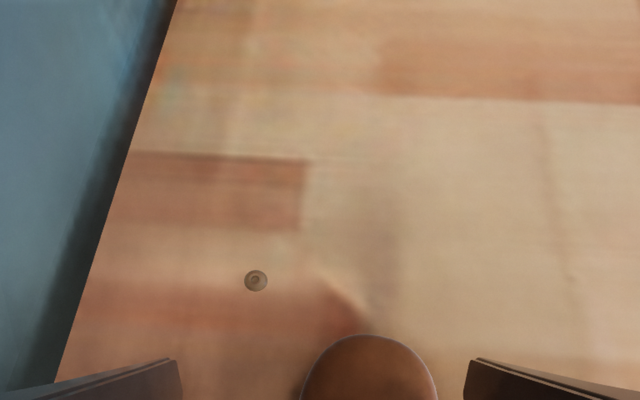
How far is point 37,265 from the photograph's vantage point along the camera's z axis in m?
0.146

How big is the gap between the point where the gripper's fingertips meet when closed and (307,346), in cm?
3.4

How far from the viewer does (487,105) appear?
179 millimetres

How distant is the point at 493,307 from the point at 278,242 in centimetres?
6.7

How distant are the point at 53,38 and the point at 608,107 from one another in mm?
185

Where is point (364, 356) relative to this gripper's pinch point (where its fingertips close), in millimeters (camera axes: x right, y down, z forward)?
(10, -1, 10)

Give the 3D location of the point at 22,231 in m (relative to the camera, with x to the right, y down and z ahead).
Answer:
(-0.083, 0.009, 0.138)

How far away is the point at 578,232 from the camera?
15.4 cm

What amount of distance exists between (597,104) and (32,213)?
190mm

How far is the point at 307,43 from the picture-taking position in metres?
0.197

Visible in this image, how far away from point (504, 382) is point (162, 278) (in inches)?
4.08

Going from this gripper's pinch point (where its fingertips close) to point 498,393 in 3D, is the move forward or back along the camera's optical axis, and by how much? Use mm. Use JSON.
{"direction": "back", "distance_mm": 19}

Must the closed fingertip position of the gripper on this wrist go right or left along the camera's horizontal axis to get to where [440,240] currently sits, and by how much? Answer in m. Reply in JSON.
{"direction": "right", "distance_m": 0.037}

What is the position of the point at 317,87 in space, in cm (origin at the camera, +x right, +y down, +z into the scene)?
(-0.1, -4.2, 18.5)

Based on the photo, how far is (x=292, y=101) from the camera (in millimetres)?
182

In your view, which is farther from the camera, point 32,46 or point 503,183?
point 503,183

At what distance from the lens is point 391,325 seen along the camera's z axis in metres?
0.141

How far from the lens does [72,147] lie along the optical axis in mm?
160

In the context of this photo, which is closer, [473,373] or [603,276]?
[473,373]

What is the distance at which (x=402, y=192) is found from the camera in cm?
16.2

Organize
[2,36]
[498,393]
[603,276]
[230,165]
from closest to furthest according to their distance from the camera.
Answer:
[498,393]
[2,36]
[603,276]
[230,165]

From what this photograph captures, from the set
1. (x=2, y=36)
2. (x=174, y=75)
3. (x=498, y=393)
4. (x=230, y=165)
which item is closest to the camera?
(x=498, y=393)

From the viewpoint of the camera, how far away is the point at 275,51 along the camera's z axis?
0.195 meters

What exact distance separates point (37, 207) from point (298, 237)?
0.253 ft

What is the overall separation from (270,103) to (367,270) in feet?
0.240

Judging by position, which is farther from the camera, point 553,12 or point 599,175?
point 553,12

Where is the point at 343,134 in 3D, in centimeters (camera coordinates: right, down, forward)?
(0.8, -2.3, 17.4)
